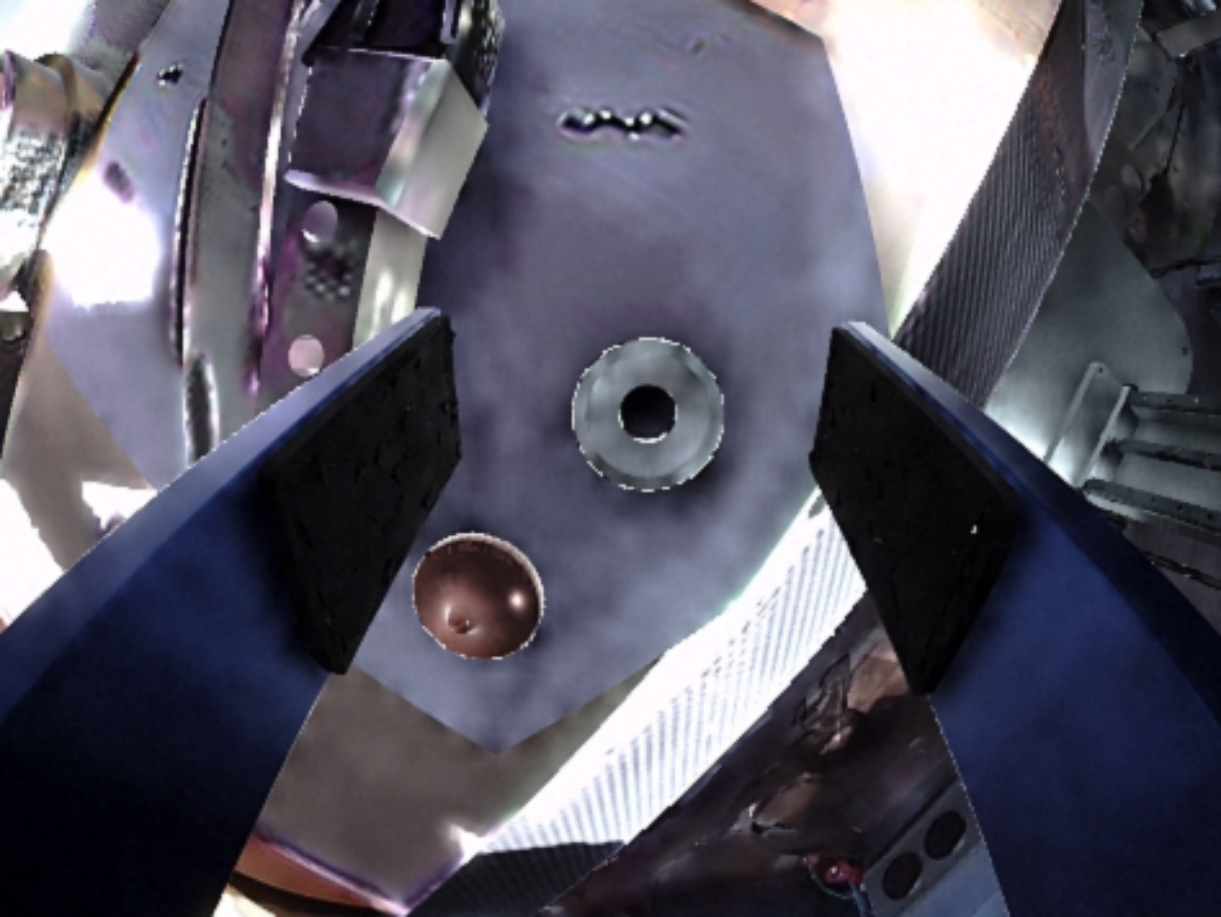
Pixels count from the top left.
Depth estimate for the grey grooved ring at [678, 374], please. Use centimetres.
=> 9.5
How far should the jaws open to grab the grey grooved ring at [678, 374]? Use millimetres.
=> 25
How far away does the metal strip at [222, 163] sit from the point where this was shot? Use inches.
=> 4.1
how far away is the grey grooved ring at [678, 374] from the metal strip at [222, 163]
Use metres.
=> 0.112
